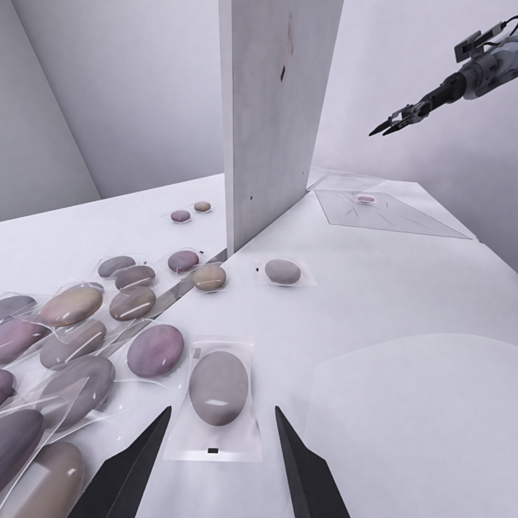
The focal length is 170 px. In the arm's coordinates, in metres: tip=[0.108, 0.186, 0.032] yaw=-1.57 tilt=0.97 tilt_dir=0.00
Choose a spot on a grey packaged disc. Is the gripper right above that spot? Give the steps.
Grey packaged disc: at (212, 436)
Where the gripper would land: (224, 415)
Error right in the picture ≈ -0.007 m
Error up in the picture ≈ -0.009 m
Picture right, in the arm's axes = (cos(yaw), sin(yaw)) = (cos(-1.57), sin(-1.57)) = (0.001, -1.000)
Picture up, in the arm's axes = (-sin(yaw), cos(yaw)) = (1.000, 0.001)
Move = error right × picture right + error up × picture up = -0.007 × (0.001, -1.000) + (-0.009) × (1.000, 0.001) = (-0.009, 0.007) m
Target = tip + move = (0.108, 0.186) + (-0.009, 0.007) = (0.099, 0.193) m
Length of the move = √((-0.009)² + 0.007²) = 0.011 m
Lined up (within 0.02 m)? 0.011 < 0.02, so yes
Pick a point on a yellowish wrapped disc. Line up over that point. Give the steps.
Yellowish wrapped disc: at (78, 311)
Where the gripper would land: (224, 415)
Error right in the picture ≈ -0.134 m
Error up in the picture ≈ 0.065 m
Picture right, in the arm's axes = (cos(yaw), sin(yaw)) = (cos(-1.57), sin(-1.57)) = (0.001, -1.000)
Picture up, in the arm's axes = (-sin(yaw), cos(yaw)) = (1.000, 0.001)
Move = error right × picture right + error up × picture up = -0.134 × (0.001, -1.000) + 0.065 × (1.000, 0.001) = (0.065, 0.134) m
Target = tip + move = (0.108, 0.186) + (0.065, 0.134) = (0.173, 0.320) m
Length of the move = √(0.065² + 0.134²) = 0.149 m
Lined up before the move (within 0.02 m)? 0.149 ≥ 0.02, so no
